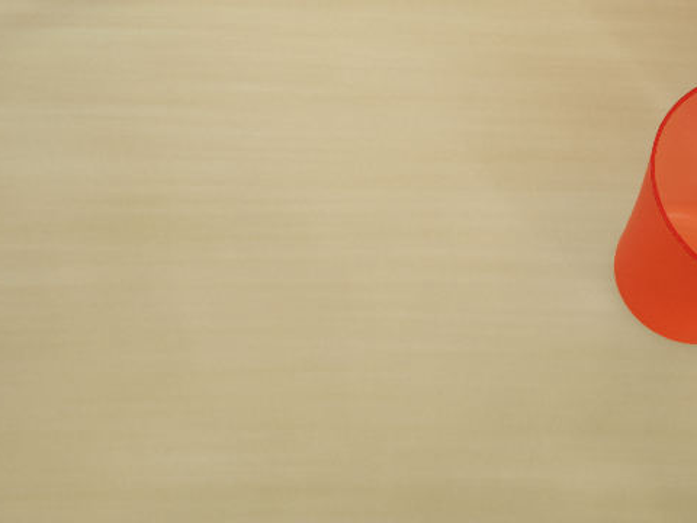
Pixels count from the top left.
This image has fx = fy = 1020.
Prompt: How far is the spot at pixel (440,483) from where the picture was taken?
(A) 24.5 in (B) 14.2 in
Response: (B)

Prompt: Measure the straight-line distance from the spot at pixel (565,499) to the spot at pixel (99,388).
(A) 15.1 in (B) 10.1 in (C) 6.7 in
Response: (C)

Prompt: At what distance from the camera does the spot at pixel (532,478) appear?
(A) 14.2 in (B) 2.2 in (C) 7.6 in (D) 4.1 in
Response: (A)

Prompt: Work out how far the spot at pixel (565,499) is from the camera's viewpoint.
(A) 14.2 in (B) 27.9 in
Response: (A)

